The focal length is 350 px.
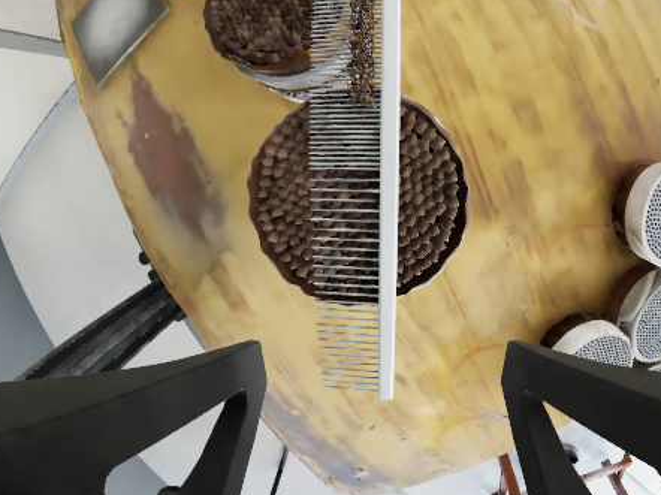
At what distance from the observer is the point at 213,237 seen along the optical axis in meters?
0.292

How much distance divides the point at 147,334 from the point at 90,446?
728 millimetres

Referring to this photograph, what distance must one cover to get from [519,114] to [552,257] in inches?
4.74

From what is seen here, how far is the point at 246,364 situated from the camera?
7.9cm

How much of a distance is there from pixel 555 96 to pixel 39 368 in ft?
2.359

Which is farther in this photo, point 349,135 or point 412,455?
point 412,455

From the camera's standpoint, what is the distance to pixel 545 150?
0.227 metres

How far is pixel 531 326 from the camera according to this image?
269 millimetres

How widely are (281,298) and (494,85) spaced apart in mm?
240

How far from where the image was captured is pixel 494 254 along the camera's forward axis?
0.844ft

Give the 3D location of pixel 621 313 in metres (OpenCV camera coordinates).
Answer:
(0.241, 0.061, 0.223)

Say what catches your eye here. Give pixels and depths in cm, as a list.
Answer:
- grey plate (139, 12): 24.0 cm
- silver metal comb (391, 82): 10.1 cm

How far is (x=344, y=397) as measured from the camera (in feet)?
1.045

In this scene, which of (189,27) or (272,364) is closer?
(189,27)

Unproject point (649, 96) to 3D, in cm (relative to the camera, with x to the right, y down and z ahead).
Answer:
(26.8, -12.7, 19.2)

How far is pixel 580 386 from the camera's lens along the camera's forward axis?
0.147 ft

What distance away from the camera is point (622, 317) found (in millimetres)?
220

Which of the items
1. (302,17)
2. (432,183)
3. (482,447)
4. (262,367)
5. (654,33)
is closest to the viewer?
(262,367)
